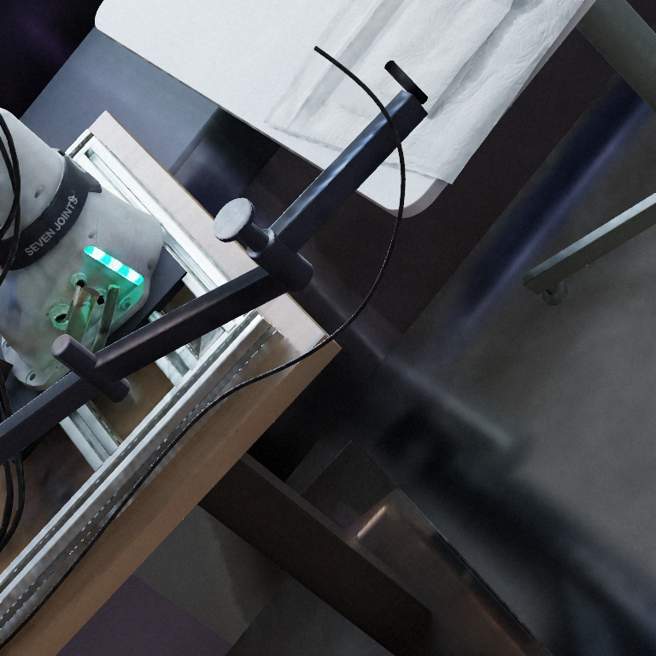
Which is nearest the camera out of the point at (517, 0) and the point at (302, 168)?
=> the point at (517, 0)
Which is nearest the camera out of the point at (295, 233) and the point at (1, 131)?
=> the point at (295, 233)
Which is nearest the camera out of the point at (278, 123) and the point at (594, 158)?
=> the point at (278, 123)
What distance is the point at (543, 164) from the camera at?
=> 3.56 m
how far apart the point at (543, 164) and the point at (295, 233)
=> 1.44 m
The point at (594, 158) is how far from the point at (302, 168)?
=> 0.43 m
